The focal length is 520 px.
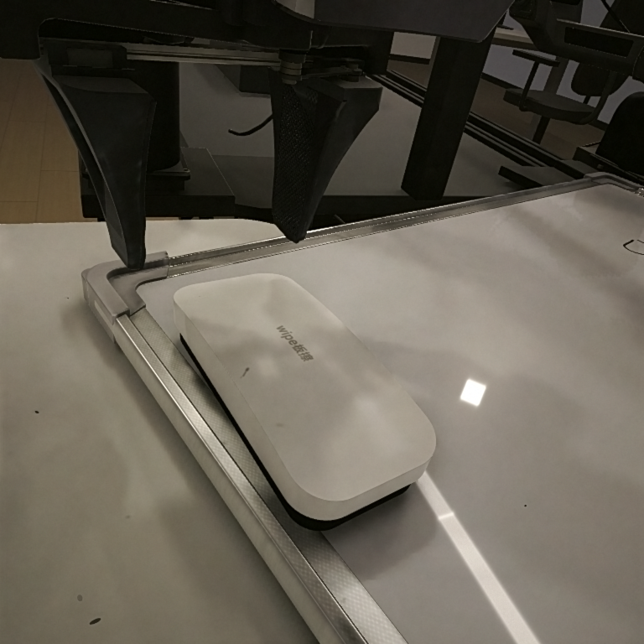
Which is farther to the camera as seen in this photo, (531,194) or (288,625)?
(531,194)

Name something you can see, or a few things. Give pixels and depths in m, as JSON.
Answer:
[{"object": "white eraser", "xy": [307, 442], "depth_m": 0.170}]

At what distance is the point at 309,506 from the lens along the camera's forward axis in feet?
0.531

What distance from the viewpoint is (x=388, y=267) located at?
1.099 feet

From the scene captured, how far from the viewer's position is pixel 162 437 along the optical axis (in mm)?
212

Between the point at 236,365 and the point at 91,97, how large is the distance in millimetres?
97

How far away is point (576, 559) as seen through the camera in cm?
18.2

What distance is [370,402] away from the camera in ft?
0.618

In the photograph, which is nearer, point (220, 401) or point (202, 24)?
point (202, 24)

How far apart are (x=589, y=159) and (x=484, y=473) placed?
0.630m

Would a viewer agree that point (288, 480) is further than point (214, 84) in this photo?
No

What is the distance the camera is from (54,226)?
1.096 ft

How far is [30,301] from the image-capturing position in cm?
26.9

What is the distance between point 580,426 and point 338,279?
151 millimetres

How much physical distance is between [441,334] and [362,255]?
0.089m

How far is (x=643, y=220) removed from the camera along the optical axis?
50.0cm

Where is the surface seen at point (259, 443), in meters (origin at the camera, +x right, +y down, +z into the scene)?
(-0.021, 0.042, 0.177)

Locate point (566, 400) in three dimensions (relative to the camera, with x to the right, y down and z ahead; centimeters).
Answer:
(12.0, 3.9, 25.4)
